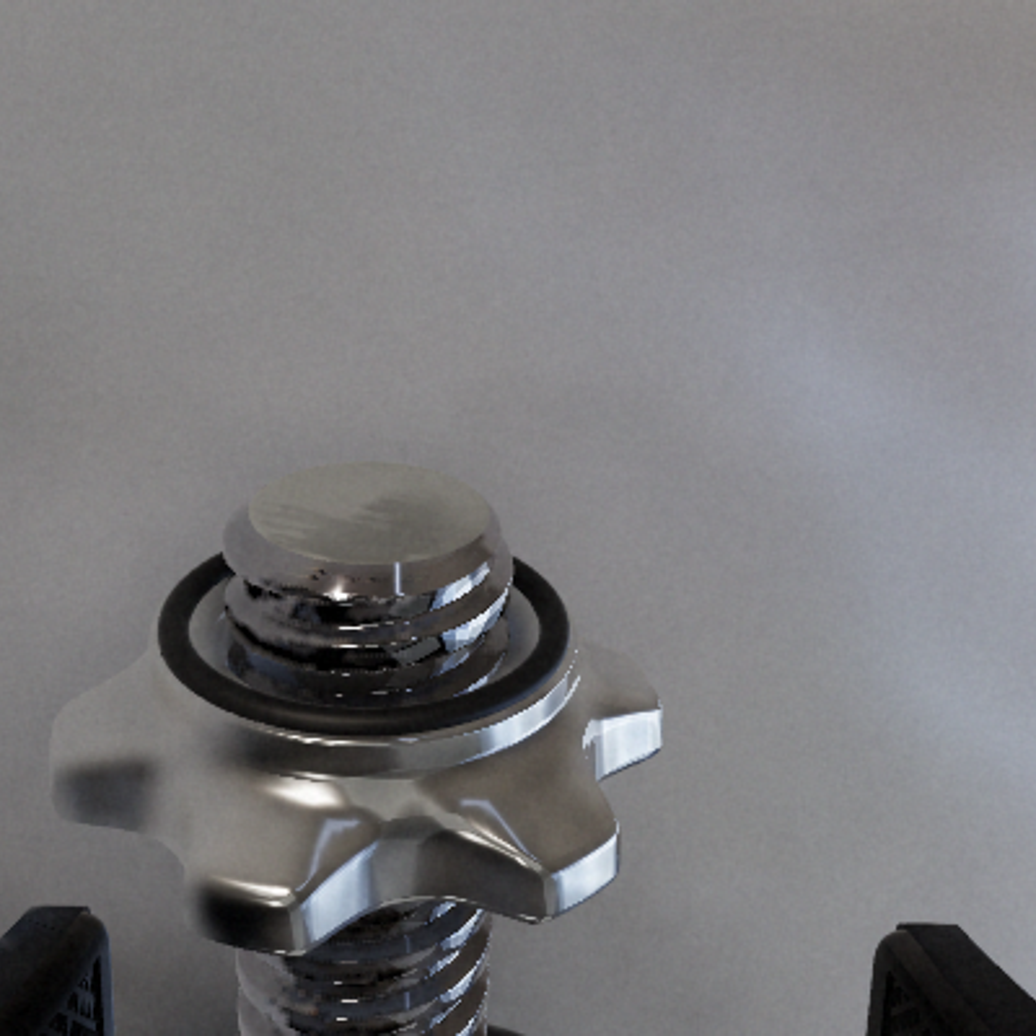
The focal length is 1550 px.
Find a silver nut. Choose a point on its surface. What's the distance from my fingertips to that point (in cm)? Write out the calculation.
Where the fingertips would meet: pixel (494, 1031), depth ≈ 11.7 cm
Silver nut: pixel (384, 783), depth ≈ 11.9 cm
Forward = object depth - fingertip depth = 11.9 - 11.7 = 0.2 cm
Right of the fingertips ≈ -0.8 cm
Down from the fingertips ≈ -1.8 cm
Total distance = √(forward² + right² + down²) = √(0.2² + (-0.8)² + (-1.8)²) = 2.0 cm
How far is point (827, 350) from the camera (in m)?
0.208
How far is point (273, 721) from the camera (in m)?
0.119
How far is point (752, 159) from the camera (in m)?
0.190
